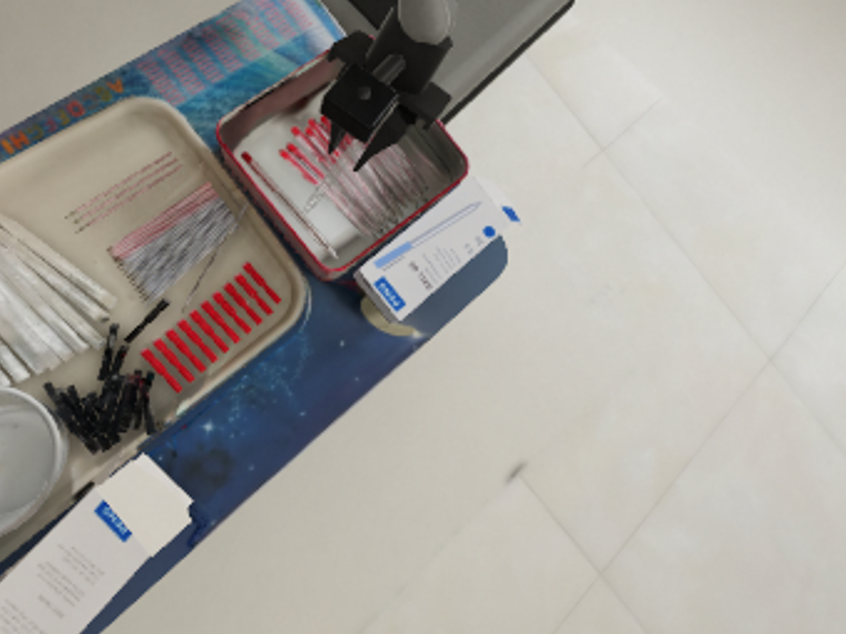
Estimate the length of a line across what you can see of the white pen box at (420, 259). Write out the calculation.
Real size ≈ 16.5 cm
Edges: (370, 299), (504, 193)
Size in pixels = √((504 - 370)² + (299 - 193)²) = 171 px
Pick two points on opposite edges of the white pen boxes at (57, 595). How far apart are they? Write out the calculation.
Real size ≈ 6.2 cm
Edges: (22, 562), (86, 623)
Size in pixels = √((86 - 22)² + (623 - 562)²) = 88 px
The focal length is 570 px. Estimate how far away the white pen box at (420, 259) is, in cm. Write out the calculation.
Depth = focal length · real size / size in pixels = 570 · 16.5 / 171 = 55.0 cm
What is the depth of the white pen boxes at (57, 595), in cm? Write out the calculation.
Depth = focal length · real size / size in pixels = 570 · 6.2 / 88 = 40.2 cm
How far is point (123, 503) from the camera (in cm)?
41.3
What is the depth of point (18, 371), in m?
0.462
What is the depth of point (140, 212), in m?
0.519
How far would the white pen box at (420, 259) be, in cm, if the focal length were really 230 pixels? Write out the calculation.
Depth = focal length · real size / size in pixels = 230 · 16.5 / 171 = 22.2 cm
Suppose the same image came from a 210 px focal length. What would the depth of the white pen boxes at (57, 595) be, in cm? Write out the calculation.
Depth = focal length · real size / size in pixels = 210 · 6.2 / 88 = 14.8 cm
